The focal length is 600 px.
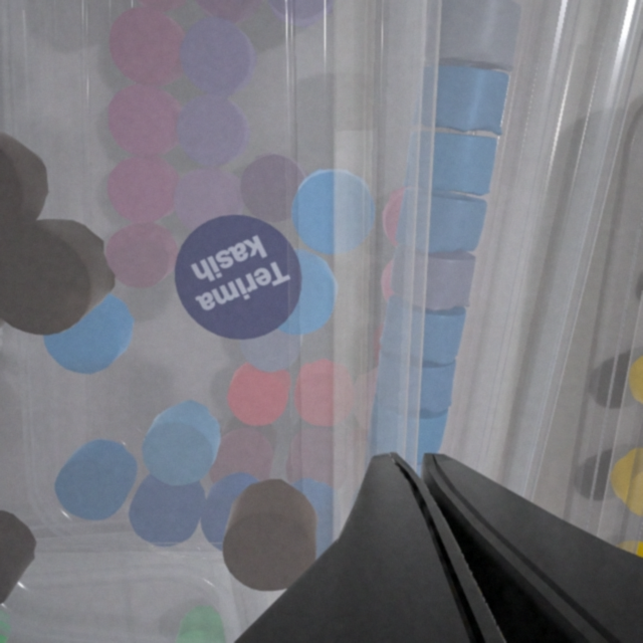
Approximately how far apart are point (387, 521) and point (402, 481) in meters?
0.01

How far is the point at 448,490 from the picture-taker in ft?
0.20

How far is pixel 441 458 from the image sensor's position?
0.249 ft

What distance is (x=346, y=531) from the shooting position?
4.6cm

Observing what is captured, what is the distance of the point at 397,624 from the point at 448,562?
11 millimetres

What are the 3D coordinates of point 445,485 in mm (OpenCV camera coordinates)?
(13, 17, 63)

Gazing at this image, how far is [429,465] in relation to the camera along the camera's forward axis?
72 millimetres

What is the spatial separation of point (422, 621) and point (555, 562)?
0.01 meters

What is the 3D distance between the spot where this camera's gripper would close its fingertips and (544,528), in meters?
0.03

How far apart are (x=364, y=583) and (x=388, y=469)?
0.108ft

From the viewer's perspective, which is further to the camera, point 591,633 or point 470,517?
point 470,517

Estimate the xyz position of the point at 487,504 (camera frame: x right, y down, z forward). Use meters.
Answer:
(0.016, 0.017, 0.056)

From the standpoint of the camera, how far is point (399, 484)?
62 millimetres

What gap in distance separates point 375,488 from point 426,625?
0.095 feet

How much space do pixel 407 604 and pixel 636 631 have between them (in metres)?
0.01

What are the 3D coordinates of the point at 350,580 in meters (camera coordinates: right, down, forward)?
(0.002, 0.016, 0.037)

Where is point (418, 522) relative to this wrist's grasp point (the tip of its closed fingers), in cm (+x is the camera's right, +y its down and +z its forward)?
(-0.3, -0.7, -3.0)

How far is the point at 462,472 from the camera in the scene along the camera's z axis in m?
0.07

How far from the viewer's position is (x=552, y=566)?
41 mm

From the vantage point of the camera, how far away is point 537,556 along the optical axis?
42 mm

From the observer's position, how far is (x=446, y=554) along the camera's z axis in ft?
0.14
